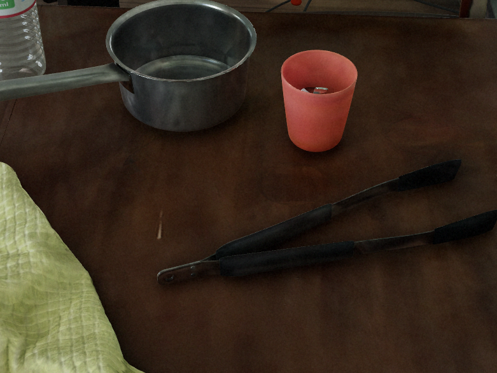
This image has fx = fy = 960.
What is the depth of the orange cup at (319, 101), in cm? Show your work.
Physical size ≈ 10.4 cm
Edges: (319, 50), (319, 152)
Size in the image = 152 - 50 = 102 px
Distance = focal length × physical size / size in the image = 960 × 10.4 / 102 = 97.9 cm
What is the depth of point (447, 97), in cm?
107.6
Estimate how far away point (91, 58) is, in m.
1.100
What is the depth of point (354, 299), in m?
0.842
